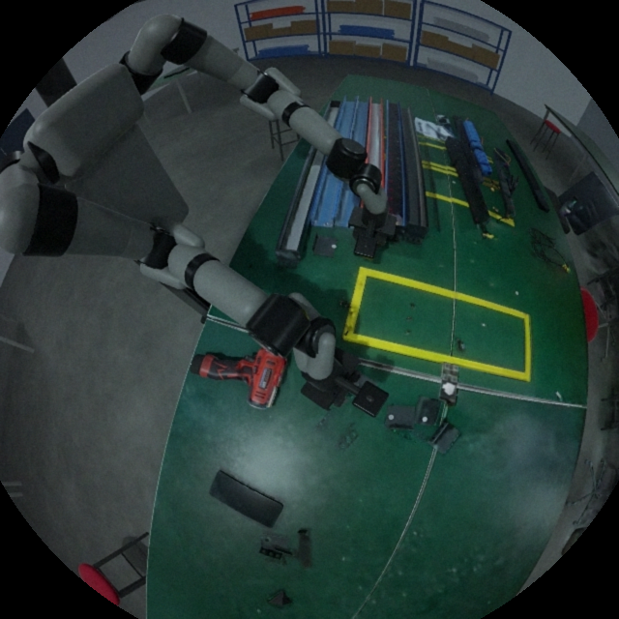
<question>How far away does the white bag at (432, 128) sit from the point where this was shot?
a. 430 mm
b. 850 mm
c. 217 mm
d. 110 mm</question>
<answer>b. 850 mm</answer>
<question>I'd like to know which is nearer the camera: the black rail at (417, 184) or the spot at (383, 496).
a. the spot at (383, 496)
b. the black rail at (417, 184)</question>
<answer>a. the spot at (383, 496)</answer>
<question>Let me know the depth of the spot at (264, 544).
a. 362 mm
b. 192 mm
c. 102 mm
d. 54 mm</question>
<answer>a. 362 mm</answer>
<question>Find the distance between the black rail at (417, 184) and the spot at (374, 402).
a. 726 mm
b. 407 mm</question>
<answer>a. 726 mm</answer>
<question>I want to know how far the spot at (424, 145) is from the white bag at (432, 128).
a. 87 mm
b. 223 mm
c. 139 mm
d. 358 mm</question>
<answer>b. 223 mm</answer>
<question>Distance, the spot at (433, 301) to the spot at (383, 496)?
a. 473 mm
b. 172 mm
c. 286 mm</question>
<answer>a. 473 mm</answer>
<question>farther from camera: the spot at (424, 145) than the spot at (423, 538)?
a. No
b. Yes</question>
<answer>b. Yes</answer>
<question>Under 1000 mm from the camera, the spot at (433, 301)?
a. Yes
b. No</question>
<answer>a. Yes</answer>
